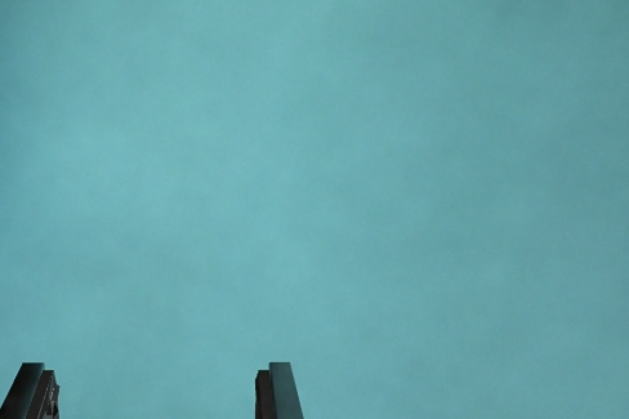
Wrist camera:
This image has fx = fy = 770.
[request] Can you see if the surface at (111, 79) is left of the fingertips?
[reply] Yes.
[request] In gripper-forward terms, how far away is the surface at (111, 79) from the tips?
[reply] Approx. 0.310 metres.
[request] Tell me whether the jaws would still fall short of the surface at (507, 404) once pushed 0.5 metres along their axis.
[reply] No.
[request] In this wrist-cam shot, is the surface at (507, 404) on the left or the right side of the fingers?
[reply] Right.
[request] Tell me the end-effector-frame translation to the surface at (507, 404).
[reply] Right 0.170 metres, down 0.169 metres, forward 0.226 metres.
